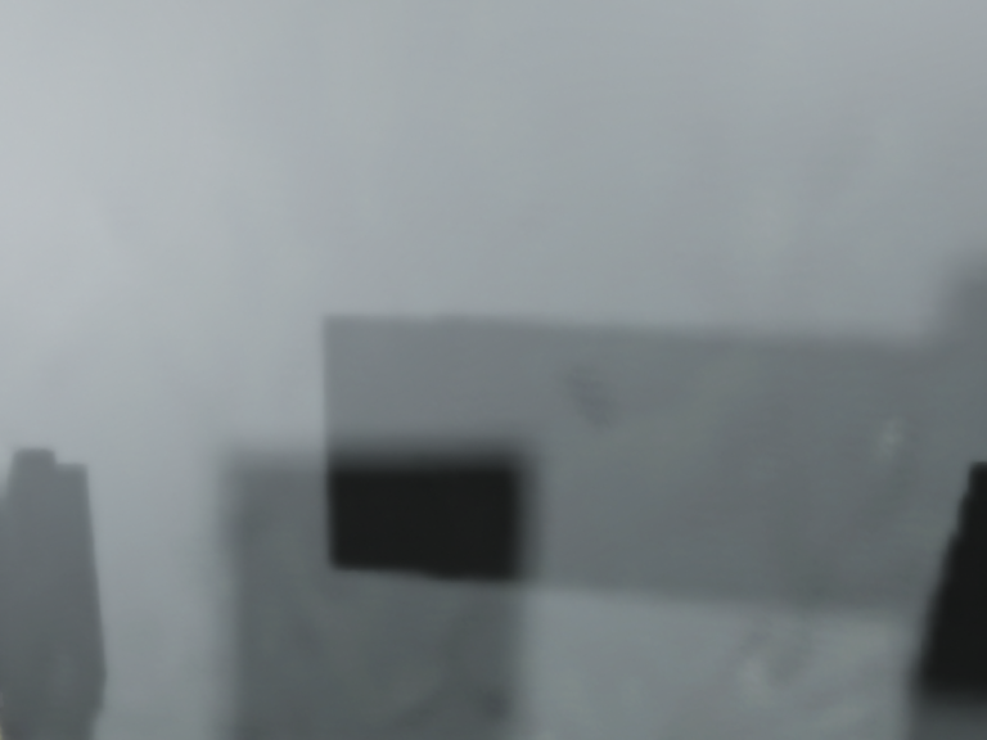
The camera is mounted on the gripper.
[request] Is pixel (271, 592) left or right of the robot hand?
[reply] left
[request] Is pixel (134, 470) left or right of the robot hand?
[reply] left
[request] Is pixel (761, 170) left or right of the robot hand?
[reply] right
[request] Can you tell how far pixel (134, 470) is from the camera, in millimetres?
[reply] 112mm
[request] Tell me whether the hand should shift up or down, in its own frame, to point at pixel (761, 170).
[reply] up
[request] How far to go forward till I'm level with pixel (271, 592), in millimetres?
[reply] 28mm
